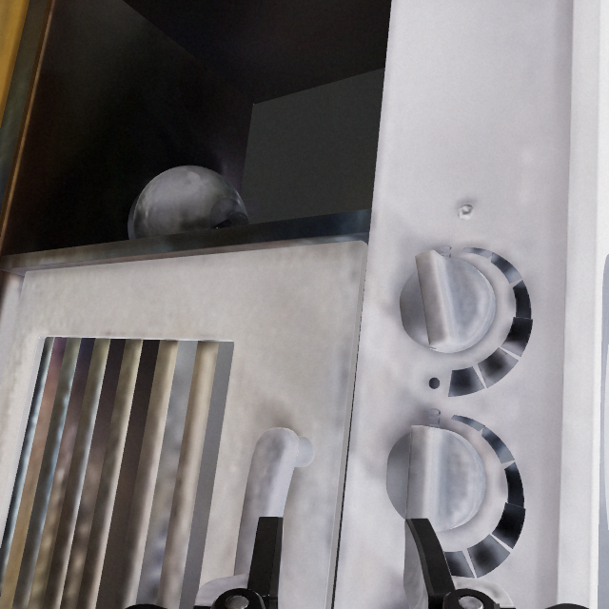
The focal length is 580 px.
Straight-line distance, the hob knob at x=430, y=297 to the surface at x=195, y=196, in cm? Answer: 37 centimeters
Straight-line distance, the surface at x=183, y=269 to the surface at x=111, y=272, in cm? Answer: 7 centimeters
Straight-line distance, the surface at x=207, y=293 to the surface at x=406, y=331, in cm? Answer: 14 centimeters
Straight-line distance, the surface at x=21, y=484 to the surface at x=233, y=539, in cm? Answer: 20 centimeters
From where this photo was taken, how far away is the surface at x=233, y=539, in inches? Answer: 11 inches
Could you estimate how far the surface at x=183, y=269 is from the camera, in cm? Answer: 35 centimeters
